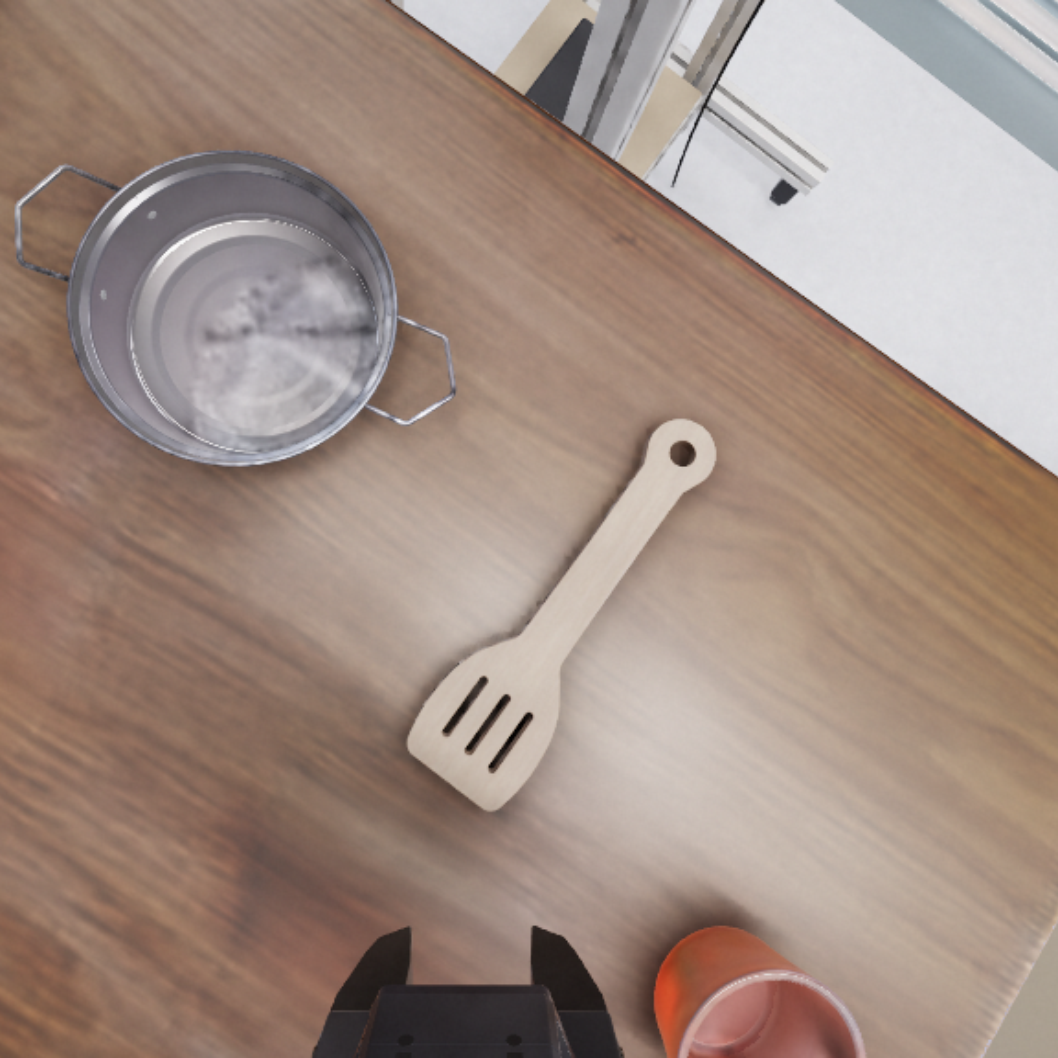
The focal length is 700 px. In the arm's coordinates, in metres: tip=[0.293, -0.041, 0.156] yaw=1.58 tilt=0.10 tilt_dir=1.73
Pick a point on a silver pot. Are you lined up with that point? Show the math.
Silver pot: at (197, 307)
Spot straight below the gripper: (458, 852)
Offset right in the image ≈ -0.091 m
Offset up in the image ≈ 0.190 m
Image right, in the arm's axes = (cos(yaw), sin(yaw)) = (cos(1.58), sin(1.58)) = (-0.009, 1.000)
Image up, in the arm's axes = (-sin(yaw), cos(yaw)) = (-1.000, -0.009)
Move = offset right * image right + offset up * image up = -0.091 * (-0.009, 1.000) + 0.190 * (-1.000, -0.009) = (-0.189, -0.093) m
Goal = tip + move = (0.293, -0.041) + (-0.189, -0.093) = (0.104, -0.134) m
Distance to move = sqrt((-0.189)^2 + (-0.093)^2) = 0.211 m
Lined up (within 0.02 m)? 0.211 >= 0.02, so no
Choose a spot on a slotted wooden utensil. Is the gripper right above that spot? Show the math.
Slotted wooden utensil: at (564, 619)
Spot straight below the gripper: (458, 852)
Offset right in the image ≈ 0.037 m
Offset up in the image ≈ 0.082 m
Image right, in the arm's axes = (cos(yaw), sin(yaw)) = (cos(1.58), sin(1.58)) = (-0.009, 1.000)
Image up, in the arm's axes = (-sin(yaw), cos(yaw)) = (-1.000, -0.009)
Move = offset right * image right + offset up * image up = 0.037 * (-0.009, 1.000) + 0.082 * (-1.000, -0.009) = (-0.082, 0.036) m
Goal = tip + move = (0.293, -0.041) + (-0.082, 0.036) = (0.211, -0.005) m
Distance to move = sqrt((-0.082)^2 + 0.036^2) = 0.090 m
Lined up (within 0.02 m)? 0.090 >= 0.02, so no
